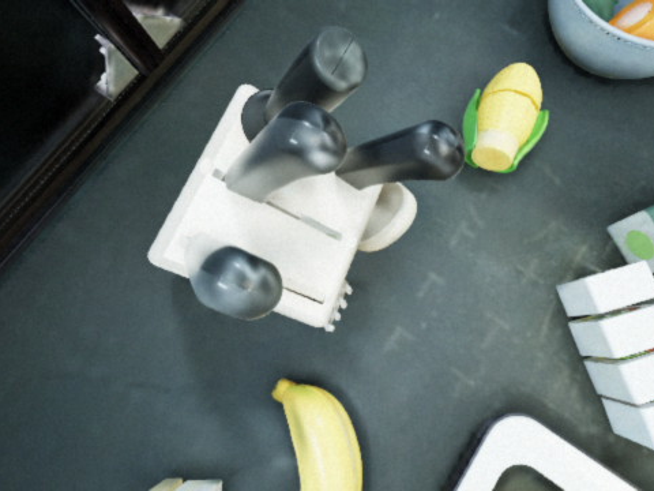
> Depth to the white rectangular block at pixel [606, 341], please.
I'd say 7.0 inches.
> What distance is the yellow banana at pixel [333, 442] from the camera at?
Close to 7.6 inches.
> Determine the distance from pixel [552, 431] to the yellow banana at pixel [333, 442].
Roughly 4.5 inches.
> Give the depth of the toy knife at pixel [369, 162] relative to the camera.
Roughly 4.5 inches.
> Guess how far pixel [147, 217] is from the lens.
Estimated at 10.8 inches.
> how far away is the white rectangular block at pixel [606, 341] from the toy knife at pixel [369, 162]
About 6.6 inches apart.
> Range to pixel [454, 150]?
3.7 inches.
